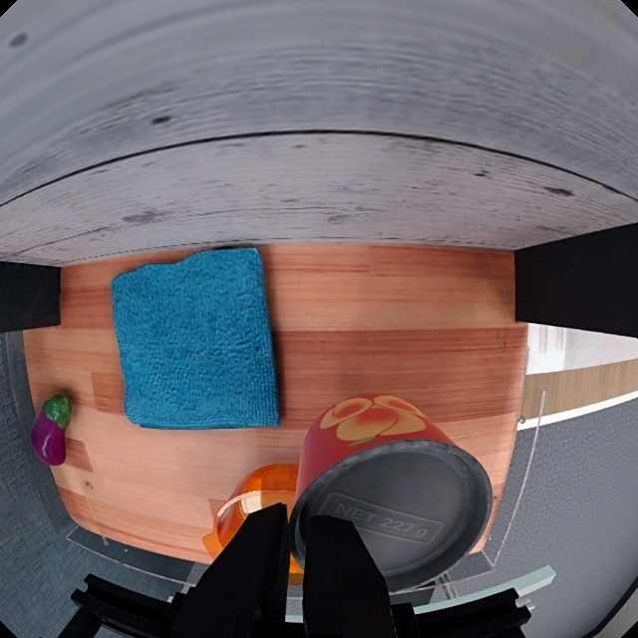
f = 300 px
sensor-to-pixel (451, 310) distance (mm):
171
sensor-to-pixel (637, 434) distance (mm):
807
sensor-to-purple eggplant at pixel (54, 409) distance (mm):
156
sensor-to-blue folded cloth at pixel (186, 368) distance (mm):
165
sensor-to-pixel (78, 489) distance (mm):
182
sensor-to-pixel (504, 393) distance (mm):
174
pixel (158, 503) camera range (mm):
181
